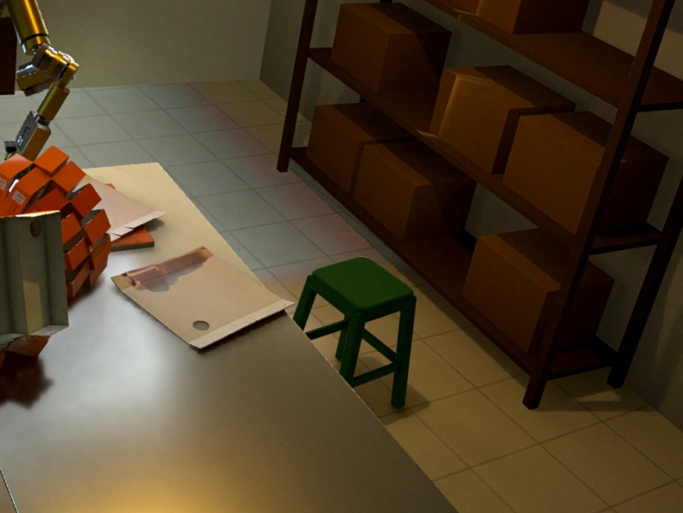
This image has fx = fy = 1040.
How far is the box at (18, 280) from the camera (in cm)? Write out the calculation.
Physical size ≈ 24.8 cm
Endpoints: (11, 215), (25, 335)
Size in the image = √((25 − 11)² + (335 − 215)²) = 121 px
Depth = focal length × physical size / size in the image = 1040 × 24.8 / 121 = 213.2 cm
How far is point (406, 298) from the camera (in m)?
3.24
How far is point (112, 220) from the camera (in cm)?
281.0
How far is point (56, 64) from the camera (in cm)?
255.9
